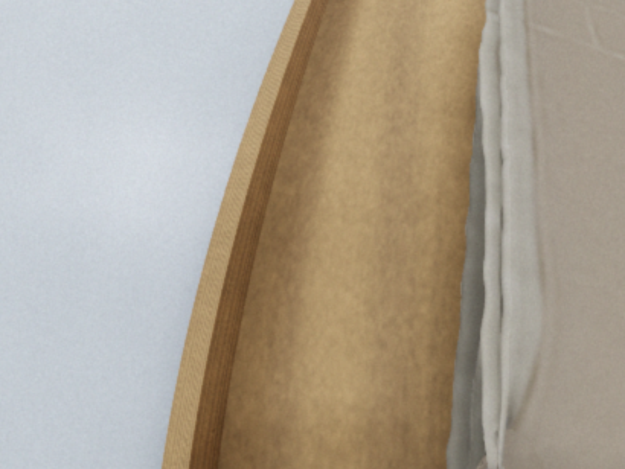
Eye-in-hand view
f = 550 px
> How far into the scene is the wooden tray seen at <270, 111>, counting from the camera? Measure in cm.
19.1 cm
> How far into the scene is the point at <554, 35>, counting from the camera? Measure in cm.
16.0 cm
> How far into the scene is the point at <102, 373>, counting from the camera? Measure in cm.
18.2 cm
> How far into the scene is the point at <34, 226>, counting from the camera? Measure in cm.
22.8 cm
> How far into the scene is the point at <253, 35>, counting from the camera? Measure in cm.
26.0 cm
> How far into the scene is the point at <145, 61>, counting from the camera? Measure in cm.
27.0 cm
